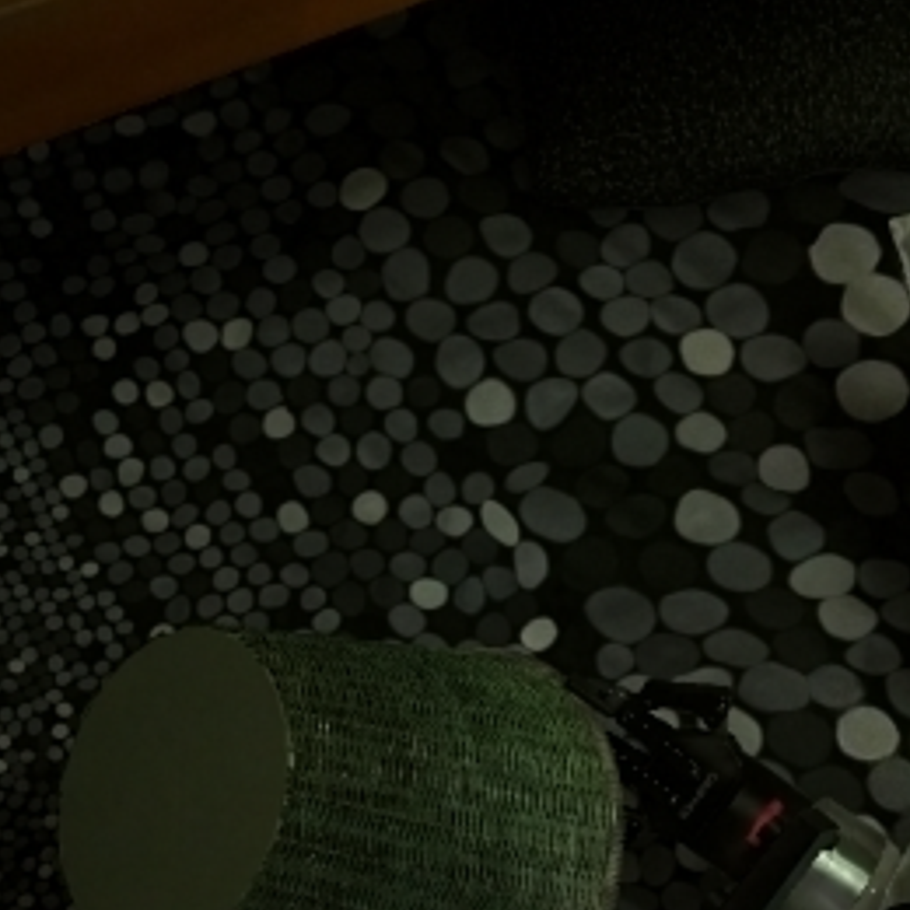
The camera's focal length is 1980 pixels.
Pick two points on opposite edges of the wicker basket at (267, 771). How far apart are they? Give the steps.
True span ≈ 34.6 cm
Opposite edges: (60, 822), (619, 875)
Span in the image = √((619 - 60)² + (875 - 822)²) = 562 px
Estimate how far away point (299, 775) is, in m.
1.08
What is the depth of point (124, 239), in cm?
164.8
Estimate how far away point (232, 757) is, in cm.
110.8
